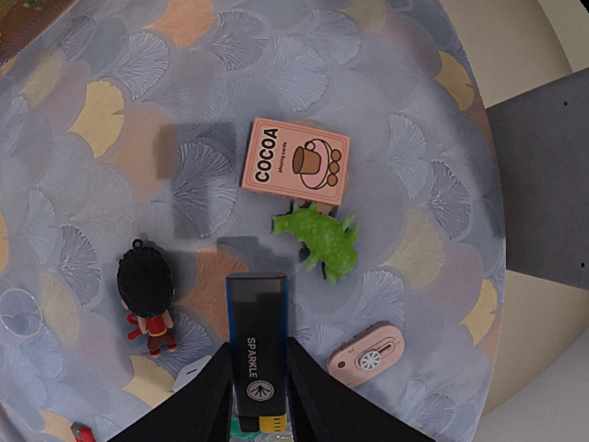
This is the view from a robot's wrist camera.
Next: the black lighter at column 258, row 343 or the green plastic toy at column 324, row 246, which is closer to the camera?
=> black lighter
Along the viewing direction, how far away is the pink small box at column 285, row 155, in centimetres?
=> 14
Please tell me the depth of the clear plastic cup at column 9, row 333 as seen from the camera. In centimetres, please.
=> 9
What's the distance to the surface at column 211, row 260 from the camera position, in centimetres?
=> 15
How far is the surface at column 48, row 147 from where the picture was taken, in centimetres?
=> 13
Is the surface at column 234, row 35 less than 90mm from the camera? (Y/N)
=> N
